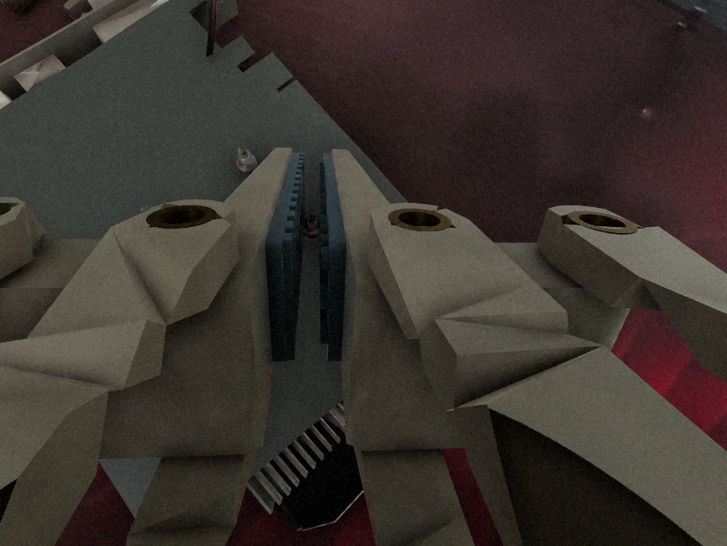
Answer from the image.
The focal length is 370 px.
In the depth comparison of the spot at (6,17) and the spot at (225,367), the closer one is the spot at (225,367).
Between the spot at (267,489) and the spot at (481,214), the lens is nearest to the spot at (267,489).
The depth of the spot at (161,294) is 0.024m.
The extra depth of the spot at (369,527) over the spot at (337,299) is 0.086m.
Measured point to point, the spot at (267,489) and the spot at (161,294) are 0.108m apart.
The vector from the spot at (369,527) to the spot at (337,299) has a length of 0.122m.
